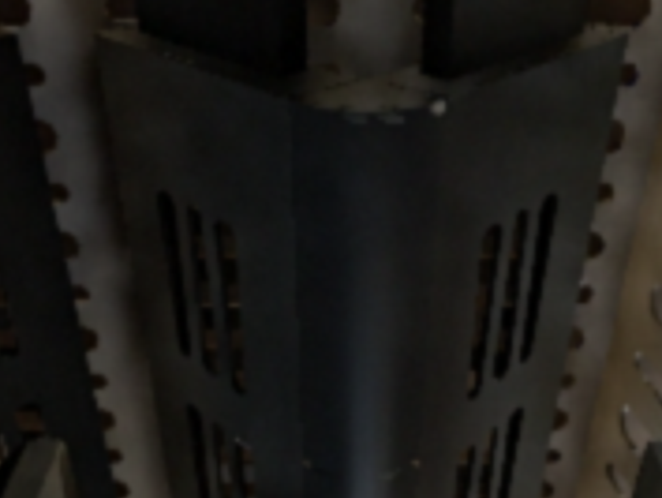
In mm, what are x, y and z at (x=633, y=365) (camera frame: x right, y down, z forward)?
(68, 26, 180)

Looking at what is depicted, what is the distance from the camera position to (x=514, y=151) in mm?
133

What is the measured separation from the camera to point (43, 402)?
0.577 ft

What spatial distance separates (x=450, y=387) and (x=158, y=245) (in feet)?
0.201

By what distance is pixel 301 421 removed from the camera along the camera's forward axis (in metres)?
0.143

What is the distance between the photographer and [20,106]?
15.3 centimetres

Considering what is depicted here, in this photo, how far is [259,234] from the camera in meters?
0.132

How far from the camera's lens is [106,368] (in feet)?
0.642

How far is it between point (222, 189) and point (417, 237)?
34 millimetres

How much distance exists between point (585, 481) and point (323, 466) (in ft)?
0.312

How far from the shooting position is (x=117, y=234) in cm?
17.9

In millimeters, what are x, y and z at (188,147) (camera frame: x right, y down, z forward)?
(-23, -16, 139)

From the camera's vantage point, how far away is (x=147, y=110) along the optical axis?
14.4 centimetres
